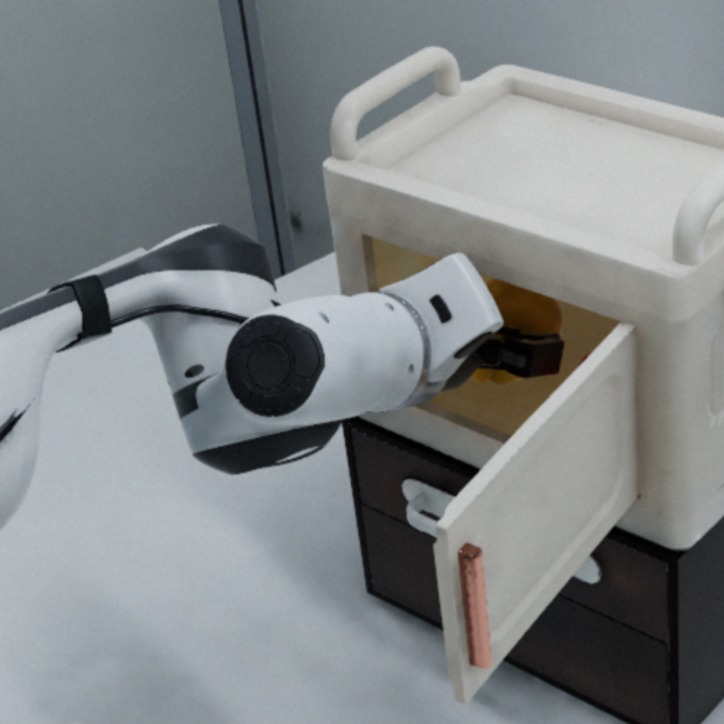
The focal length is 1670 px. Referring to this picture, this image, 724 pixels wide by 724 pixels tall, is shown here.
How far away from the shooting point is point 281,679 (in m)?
1.505

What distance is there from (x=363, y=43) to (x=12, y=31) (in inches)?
20.84

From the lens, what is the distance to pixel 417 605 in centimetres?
154.0

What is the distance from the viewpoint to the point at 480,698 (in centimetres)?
145.7

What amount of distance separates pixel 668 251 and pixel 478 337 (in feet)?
0.512

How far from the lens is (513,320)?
135.9cm

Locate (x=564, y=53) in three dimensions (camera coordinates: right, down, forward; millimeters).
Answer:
(275, -419, 2262)

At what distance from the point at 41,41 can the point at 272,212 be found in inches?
22.56

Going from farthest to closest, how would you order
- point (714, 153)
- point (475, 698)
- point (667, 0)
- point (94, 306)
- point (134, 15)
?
point (134, 15), point (667, 0), point (475, 698), point (714, 153), point (94, 306)

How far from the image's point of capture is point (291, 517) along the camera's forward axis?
5.572ft

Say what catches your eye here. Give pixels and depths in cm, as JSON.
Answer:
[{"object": "cream white cabinet", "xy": [664, 447], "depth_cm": 122.8}]

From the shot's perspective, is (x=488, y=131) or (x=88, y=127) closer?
(x=488, y=131)

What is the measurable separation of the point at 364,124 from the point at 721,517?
146.8 cm

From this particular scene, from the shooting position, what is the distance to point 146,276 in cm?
118.0

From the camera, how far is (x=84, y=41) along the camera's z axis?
102.45 inches

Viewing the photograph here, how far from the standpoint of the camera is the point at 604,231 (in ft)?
4.122

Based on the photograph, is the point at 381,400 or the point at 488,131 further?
the point at 488,131

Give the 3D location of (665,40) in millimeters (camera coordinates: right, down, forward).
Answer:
(387, -410, 2120)
